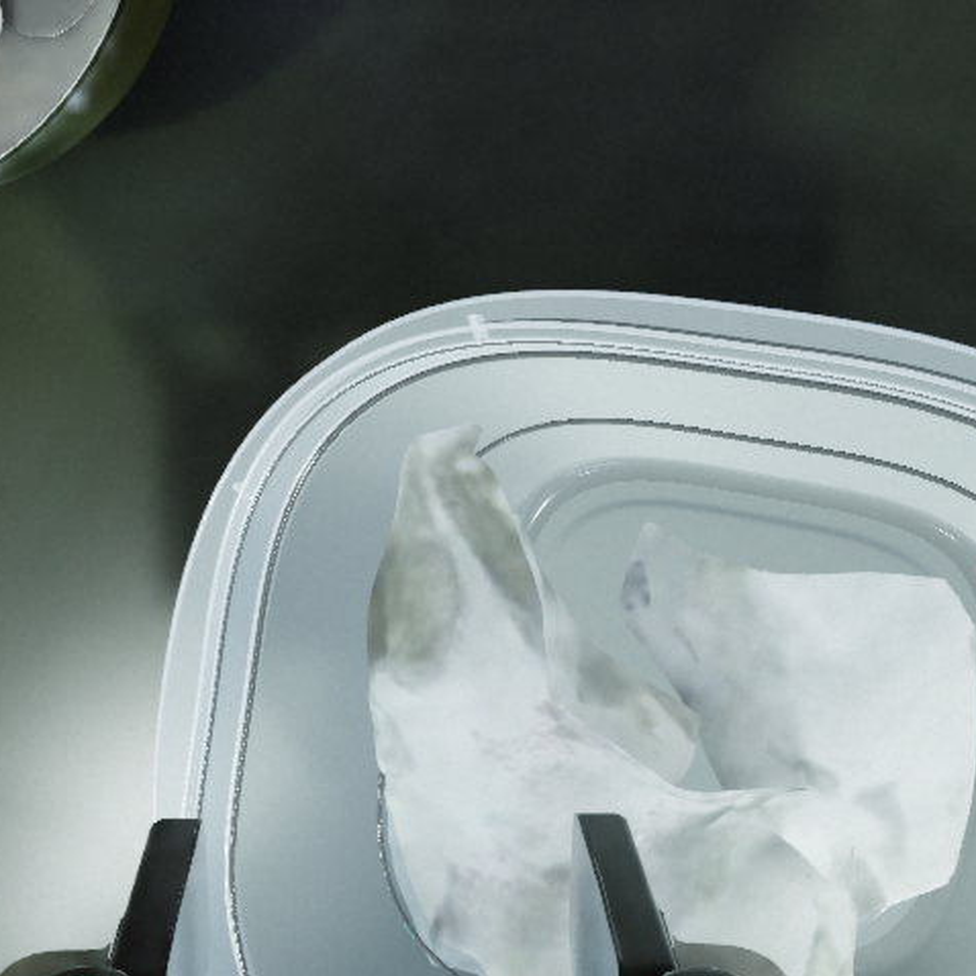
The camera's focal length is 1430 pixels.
Measured sideways from the fingers, the position of the white napkin seen at [860, 740] is 90 mm to the right.
With respect to the fingers, the spot at [846, 301] is located on the right.
The spot at [574, 162] lies to the gripper's right.
In the tool frame, the up-or-down offset from the tool line to the spot at [846, 301] is 62 mm up.
To line the gripper up with the spot at [574, 162] in its own frame, it must move 88 mm up.
